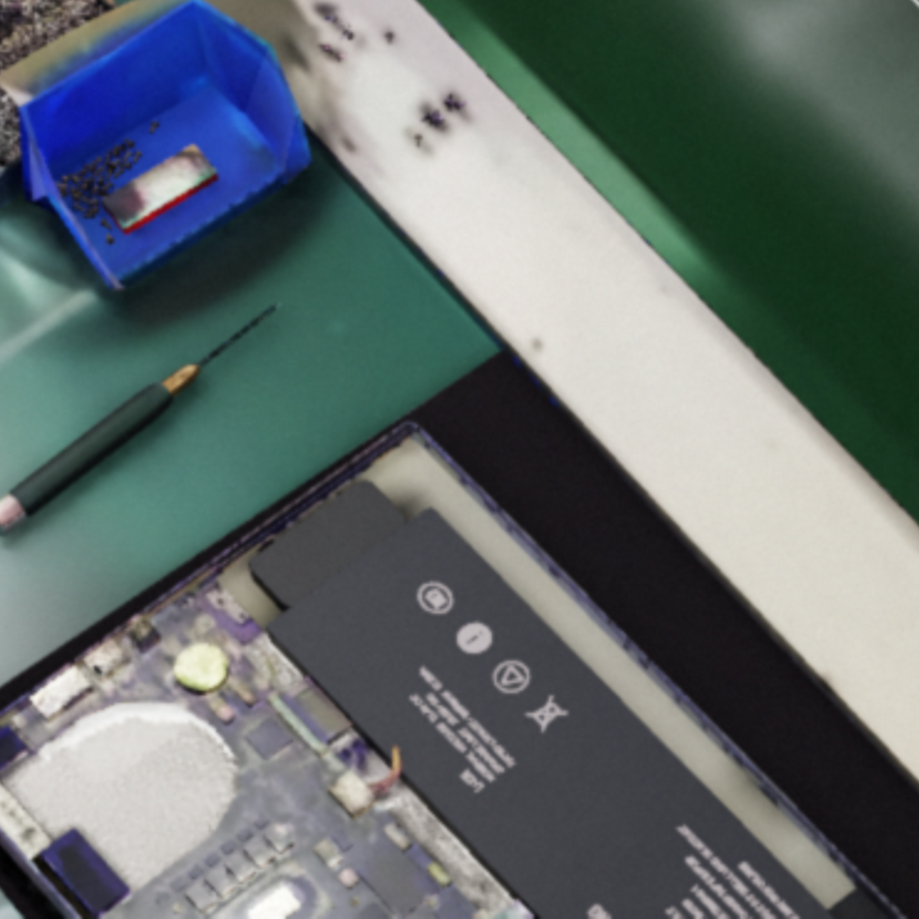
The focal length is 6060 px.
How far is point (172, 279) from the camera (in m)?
2.518
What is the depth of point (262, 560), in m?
2.413
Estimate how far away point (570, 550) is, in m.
2.423
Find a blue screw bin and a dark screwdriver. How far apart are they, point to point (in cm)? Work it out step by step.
Blue screw bin: at (130, 53), depth ≈ 252.6 cm
Dark screwdriver: at (33, 488), depth ≈ 245.2 cm
Offset across the image ≈ 18.4 cm
Depth offset = 252.6 - 245.2 = 7.4 cm
Total distance = √(offset across the image² + depth offset²) = √(18.4² + 7.4²) = 19.8 cm
